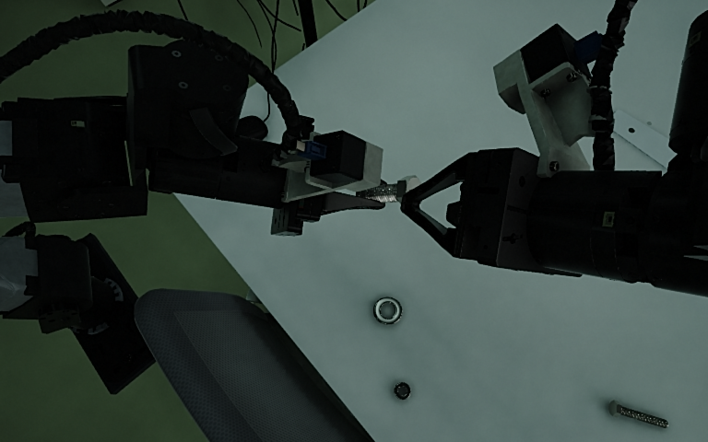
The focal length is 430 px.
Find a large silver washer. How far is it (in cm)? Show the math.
Location: (386, 299)
Opposite edges: (388, 297), (388, 325)
Size in the image = 325 − 297 = 28 px
Actual size ≈ 3.5 cm
Depth = focal length × actual size / size in the image = 430 × 3.5 / 28 = 53.8 cm
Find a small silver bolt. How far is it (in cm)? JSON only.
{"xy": [617, 408], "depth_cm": 49.3}
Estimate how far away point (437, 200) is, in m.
0.624
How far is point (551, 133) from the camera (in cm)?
24.4
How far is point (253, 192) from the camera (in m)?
0.354
